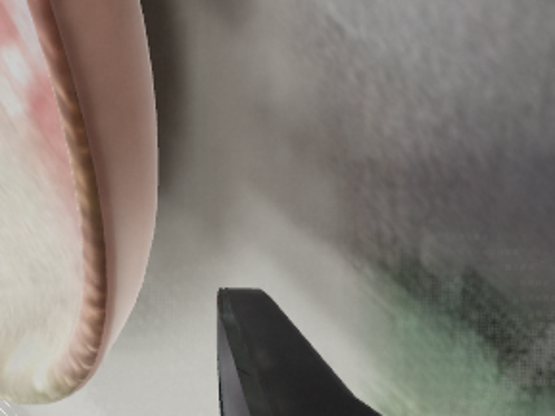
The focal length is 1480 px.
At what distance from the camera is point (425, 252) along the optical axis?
5.68 inches

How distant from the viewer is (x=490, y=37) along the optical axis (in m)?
0.119

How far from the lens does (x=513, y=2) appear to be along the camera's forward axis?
114mm

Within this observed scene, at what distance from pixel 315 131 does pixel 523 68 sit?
0.107ft

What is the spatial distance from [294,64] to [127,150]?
0.72 inches

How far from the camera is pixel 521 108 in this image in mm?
121

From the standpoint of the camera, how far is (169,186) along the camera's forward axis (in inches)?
7.07

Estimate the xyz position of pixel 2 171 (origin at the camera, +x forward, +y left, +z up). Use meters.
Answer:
(0.196, 0.037, 0.005)

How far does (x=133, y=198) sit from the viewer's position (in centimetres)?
15.2

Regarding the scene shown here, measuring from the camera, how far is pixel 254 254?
173mm

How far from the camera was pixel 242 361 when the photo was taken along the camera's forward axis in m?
0.121

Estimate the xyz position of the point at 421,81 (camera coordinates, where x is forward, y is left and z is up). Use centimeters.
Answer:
(12.9, -1.2, 1.1)

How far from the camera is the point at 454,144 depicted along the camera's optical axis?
13.1cm

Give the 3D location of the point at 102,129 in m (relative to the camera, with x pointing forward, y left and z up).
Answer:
(0.139, 0.016, 0.007)

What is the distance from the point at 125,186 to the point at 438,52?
3.8cm
